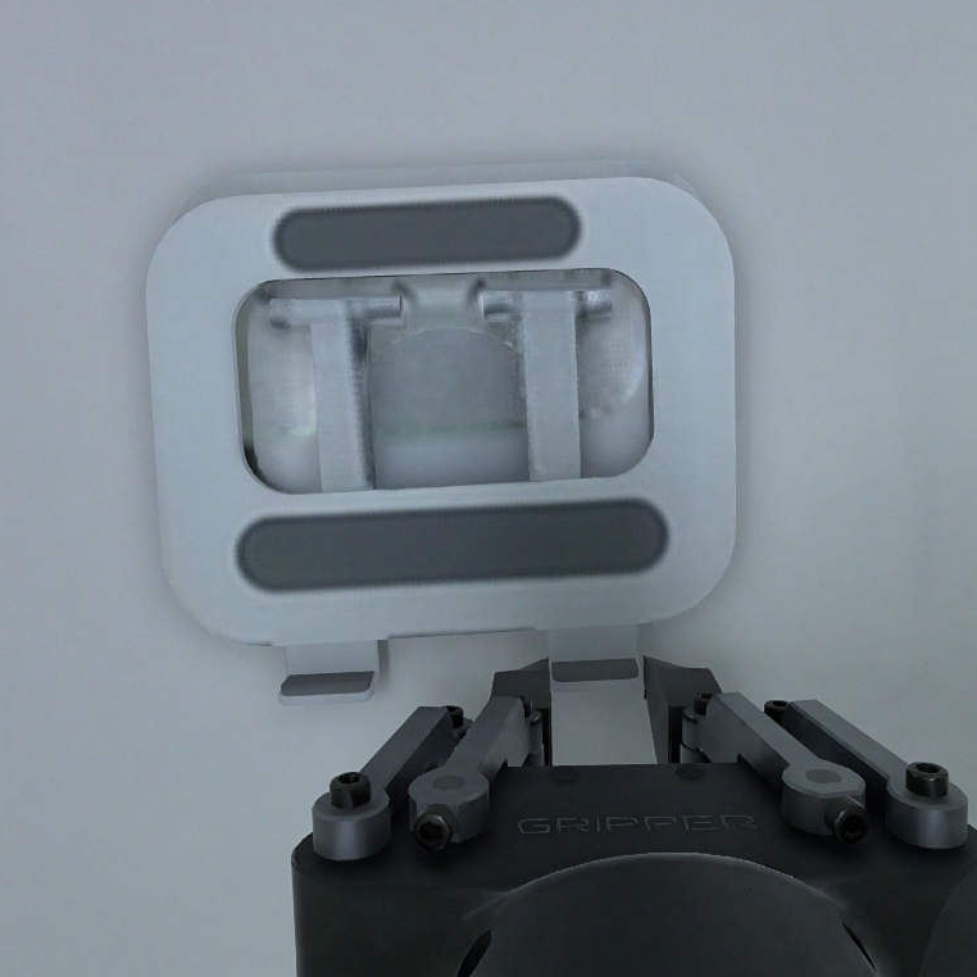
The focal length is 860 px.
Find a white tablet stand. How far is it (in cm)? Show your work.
Pixel: (481, 360)
Edge pixels: (155, 444), (735, 423)
Apparent span = √((735 − 155)² + (444 − 423)²) = 580 px
True span ≈ 15.2 cm
Depth = focal length × true span / apparent span = 860 × 15.2 / 580 = 22.5 cm
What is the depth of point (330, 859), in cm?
11.2
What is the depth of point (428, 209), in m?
0.22
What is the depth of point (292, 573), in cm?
22.9
